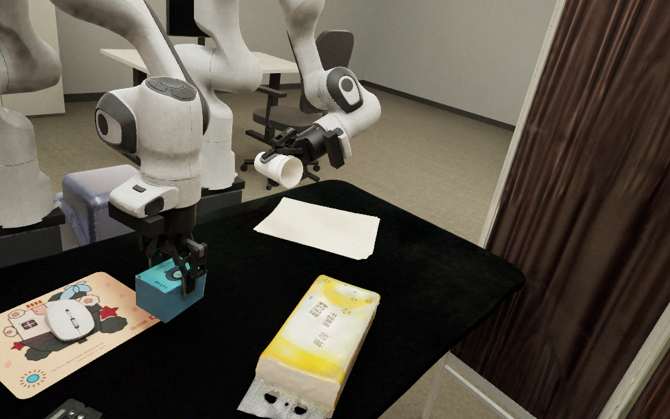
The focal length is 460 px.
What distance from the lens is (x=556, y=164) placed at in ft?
3.699

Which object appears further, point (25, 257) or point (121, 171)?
point (121, 171)

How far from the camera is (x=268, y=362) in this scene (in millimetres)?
696

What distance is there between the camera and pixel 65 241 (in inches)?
50.57

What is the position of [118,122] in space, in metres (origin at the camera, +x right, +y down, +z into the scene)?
(-0.306, -0.123, 0.647)

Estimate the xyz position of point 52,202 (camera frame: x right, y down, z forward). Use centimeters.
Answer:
(-67.2, -1.6, 109.3)

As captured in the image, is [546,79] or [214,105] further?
[214,105]

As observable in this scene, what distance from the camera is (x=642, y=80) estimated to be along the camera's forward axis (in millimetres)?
960

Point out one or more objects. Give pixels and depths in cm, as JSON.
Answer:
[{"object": "white mouse", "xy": [58, 316], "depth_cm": 77.6}, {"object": "white paper cup", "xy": [272, 173], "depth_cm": 105.1}, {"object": "yellow tissue pack", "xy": [329, 335], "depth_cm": 75.7}]

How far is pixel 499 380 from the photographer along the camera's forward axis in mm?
1382

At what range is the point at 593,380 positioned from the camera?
45.80 inches

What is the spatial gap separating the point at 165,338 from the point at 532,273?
93.1 cm

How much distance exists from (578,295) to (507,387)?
1.300ft

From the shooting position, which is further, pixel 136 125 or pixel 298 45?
pixel 298 45

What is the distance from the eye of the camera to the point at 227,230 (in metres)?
1.178

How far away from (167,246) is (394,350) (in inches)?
17.85

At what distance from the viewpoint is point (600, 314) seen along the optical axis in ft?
3.656

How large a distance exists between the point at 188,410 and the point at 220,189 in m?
0.776
